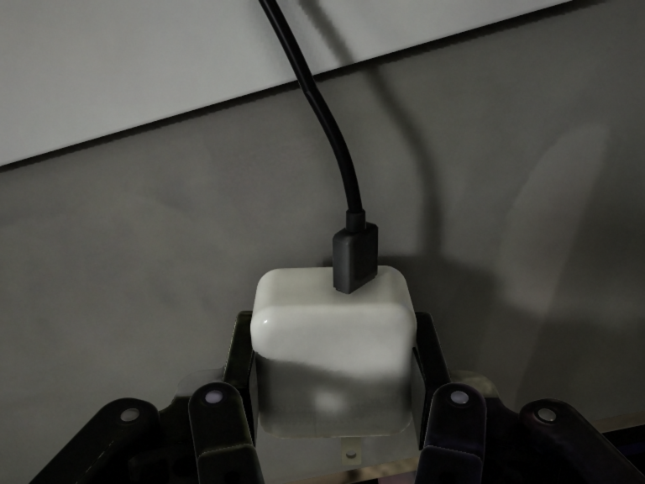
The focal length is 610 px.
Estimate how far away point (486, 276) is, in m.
0.209
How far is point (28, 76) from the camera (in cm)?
17.1
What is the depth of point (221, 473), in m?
0.117
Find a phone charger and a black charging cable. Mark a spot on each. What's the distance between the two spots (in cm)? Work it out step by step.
Phone charger: at (354, 391), depth ≈ 17.0 cm
Black charging cable: at (340, 150), depth ≈ 15.5 cm
Gap across the image ≈ 6.4 cm
Depth gap = 17.0 - 15.5 = 1.5 cm
Total distance = √(gap across the image² + depth gap²) = √(6.4² + 1.5²) = 6.6 cm
